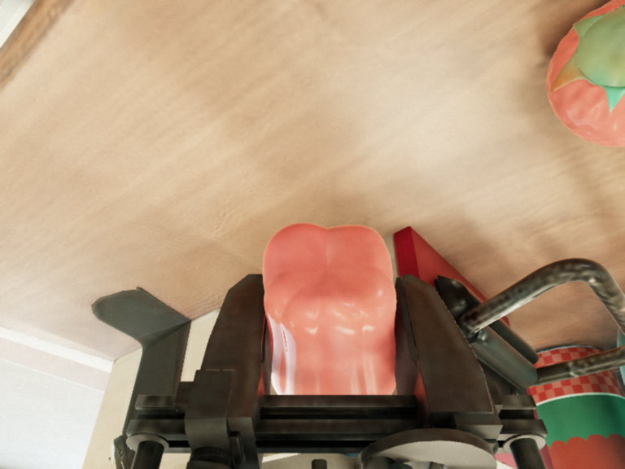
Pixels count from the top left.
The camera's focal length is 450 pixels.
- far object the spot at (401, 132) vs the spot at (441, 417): spot at (401, 132)
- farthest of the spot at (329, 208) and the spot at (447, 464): spot at (329, 208)
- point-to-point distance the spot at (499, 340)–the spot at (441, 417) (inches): 4.1
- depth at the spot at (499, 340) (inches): 7.6
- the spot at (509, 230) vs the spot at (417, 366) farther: spot at (509, 230)
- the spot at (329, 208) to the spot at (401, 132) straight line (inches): 1.9
